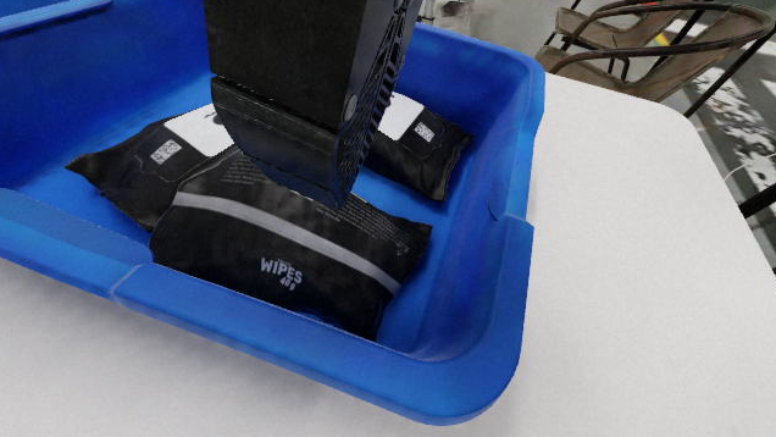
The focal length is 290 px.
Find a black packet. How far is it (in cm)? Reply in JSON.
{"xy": [155, 173], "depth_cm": 16.5}
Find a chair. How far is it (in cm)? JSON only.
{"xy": [564, 18], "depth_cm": 156.6}
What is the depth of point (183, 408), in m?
0.126
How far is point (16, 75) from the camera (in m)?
0.171
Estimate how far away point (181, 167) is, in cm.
16.6
